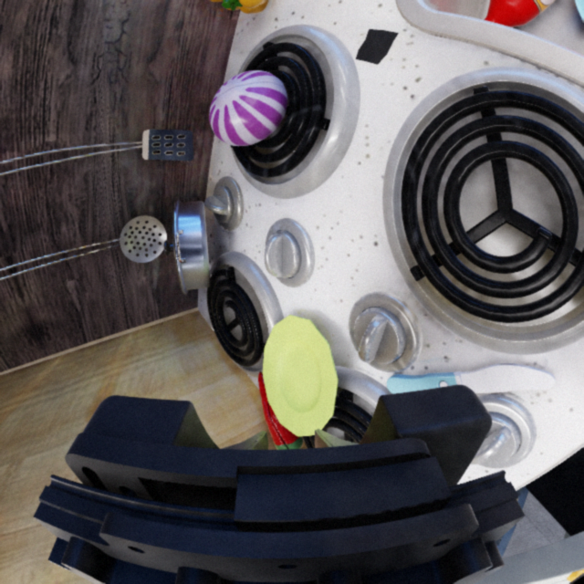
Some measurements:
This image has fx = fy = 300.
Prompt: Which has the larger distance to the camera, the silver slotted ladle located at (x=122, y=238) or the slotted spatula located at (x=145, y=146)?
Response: the silver slotted ladle

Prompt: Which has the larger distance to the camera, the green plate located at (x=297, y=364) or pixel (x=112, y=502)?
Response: the green plate located at (x=297, y=364)

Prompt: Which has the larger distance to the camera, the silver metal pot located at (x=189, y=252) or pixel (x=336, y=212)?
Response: the silver metal pot located at (x=189, y=252)

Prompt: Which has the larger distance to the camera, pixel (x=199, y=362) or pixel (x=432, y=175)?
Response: pixel (x=199, y=362)

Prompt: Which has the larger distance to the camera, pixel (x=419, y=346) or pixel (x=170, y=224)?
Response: pixel (x=170, y=224)

